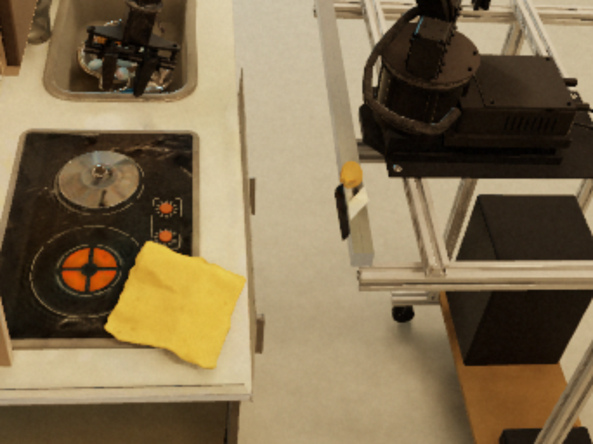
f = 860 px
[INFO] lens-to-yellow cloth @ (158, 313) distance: 79.3 centimeters
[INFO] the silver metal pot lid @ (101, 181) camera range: 89.5 centimeters
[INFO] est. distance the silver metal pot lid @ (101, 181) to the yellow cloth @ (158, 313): 17.8 centimeters
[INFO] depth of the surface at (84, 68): 107.9 centimeters
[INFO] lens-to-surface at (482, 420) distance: 144.5 centimeters
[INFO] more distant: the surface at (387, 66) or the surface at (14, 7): the surface at (387, 66)
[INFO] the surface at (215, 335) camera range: 79.2 centimeters
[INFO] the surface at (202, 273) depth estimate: 82.6 centimeters
